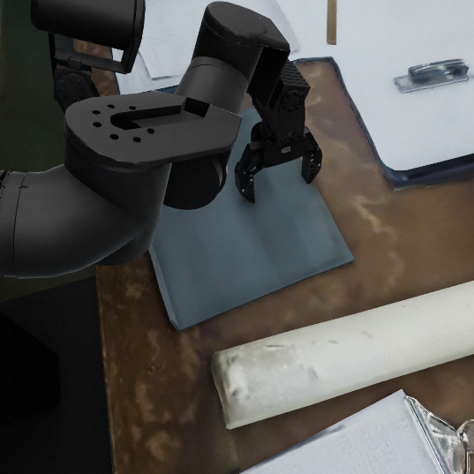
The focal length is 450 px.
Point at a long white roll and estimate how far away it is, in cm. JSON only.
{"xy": [296, 379], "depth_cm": 54.7}
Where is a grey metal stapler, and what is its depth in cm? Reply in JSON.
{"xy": [425, 73], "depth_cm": 92.8}
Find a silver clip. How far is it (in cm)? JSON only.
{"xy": [432, 431], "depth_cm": 58.0}
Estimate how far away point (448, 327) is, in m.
0.577
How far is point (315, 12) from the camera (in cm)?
109.9
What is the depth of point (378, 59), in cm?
100.1
